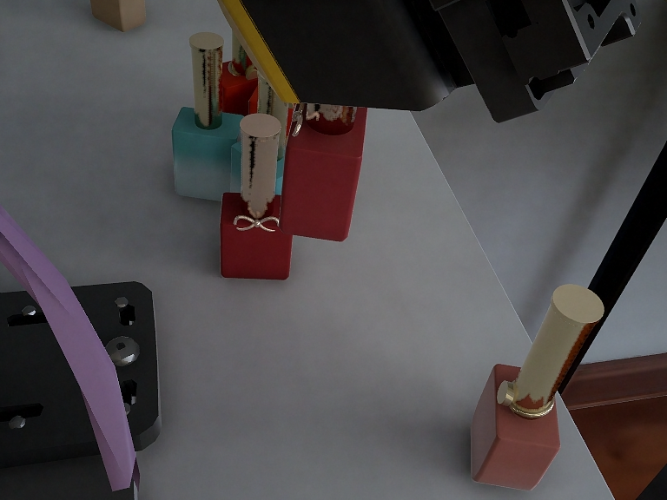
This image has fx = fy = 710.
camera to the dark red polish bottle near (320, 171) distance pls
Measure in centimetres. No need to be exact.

Approximately 20cm.

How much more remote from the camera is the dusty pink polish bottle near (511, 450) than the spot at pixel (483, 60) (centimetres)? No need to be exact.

The dusty pink polish bottle near (511, 450) is 11cm farther back.

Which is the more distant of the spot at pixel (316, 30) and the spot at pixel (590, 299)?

Looks like the spot at pixel (590, 299).

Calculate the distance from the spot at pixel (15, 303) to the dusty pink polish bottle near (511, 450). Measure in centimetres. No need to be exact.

I get 19cm.

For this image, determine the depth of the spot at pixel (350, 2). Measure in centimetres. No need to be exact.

The depth is 14cm.

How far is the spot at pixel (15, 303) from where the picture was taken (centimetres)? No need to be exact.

Its depth is about 26cm.

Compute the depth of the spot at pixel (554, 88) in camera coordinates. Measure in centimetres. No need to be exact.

Around 12cm.

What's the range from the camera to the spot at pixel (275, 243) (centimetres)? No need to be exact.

Roughly 30cm.

